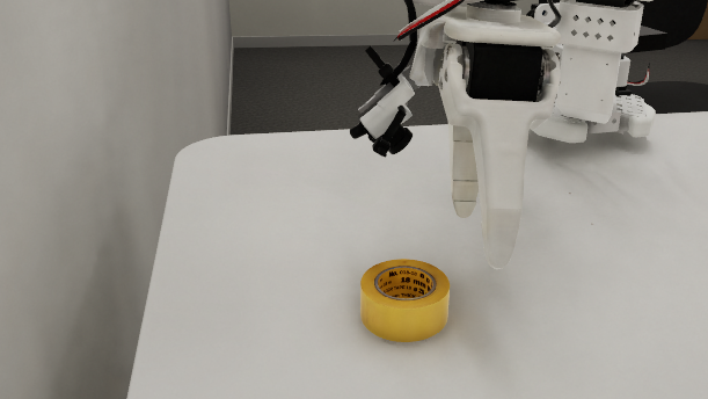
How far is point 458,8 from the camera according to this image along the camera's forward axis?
313 mm

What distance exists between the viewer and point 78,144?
0.429 metres

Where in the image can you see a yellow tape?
(386, 312)

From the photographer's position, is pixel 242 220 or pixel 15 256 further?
pixel 242 220

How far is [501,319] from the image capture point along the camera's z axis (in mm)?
328

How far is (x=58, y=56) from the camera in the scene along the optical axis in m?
0.396

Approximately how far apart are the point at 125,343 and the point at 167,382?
0.257 m

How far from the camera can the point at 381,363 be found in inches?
11.88

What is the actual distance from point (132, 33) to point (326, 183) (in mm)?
285

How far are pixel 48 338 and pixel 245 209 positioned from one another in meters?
0.128

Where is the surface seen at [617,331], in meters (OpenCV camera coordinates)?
(0.124, 0.062, 0.317)

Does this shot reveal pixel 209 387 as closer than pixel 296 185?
Yes

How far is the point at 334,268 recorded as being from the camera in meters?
0.371

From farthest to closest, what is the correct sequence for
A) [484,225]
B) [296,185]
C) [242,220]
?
[296,185] → [242,220] → [484,225]

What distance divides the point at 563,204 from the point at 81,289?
29.4 cm

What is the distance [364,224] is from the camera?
0.414m

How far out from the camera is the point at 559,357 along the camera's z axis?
30.2cm

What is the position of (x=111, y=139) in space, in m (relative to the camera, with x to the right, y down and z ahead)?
(-0.174, -0.044, 0.524)
